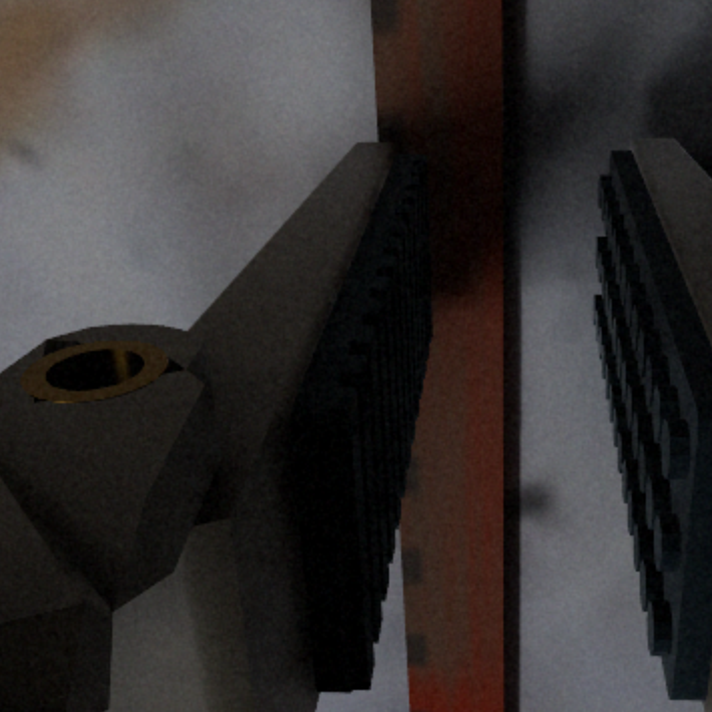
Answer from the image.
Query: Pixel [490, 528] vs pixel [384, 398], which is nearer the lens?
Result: pixel [384, 398]
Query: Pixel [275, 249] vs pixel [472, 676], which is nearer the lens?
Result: pixel [275, 249]
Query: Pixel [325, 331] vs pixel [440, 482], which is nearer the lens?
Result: pixel [325, 331]
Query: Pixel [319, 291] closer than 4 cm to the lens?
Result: no
